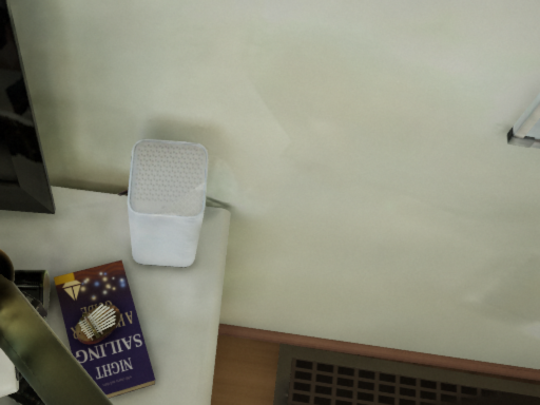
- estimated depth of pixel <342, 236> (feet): 4.4
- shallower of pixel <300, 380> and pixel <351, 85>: pixel <351, 85>
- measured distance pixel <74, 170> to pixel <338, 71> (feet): 1.6
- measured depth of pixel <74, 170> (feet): 4.0
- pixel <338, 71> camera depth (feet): 3.1
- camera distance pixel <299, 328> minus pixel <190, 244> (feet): 2.2
